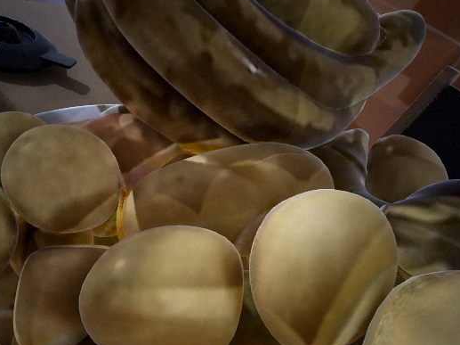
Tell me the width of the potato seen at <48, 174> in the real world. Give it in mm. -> 39 mm
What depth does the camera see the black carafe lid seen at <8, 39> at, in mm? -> About 289 mm.
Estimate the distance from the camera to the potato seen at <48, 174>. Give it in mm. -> About 115 mm from the camera.
